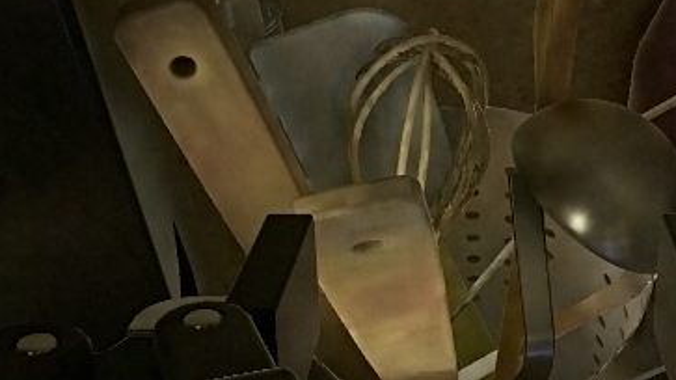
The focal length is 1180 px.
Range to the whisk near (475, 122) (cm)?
I'd estimate 34.8 centimetres.

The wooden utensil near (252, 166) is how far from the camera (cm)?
32.3 centimetres, roughly.

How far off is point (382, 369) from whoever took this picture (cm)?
33.1 centimetres from the camera.

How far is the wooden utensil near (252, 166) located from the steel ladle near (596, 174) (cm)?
Estimated: 9.2 centimetres.

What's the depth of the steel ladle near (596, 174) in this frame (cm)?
Looks like 30.6 centimetres.

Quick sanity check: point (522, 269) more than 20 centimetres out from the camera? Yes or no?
yes

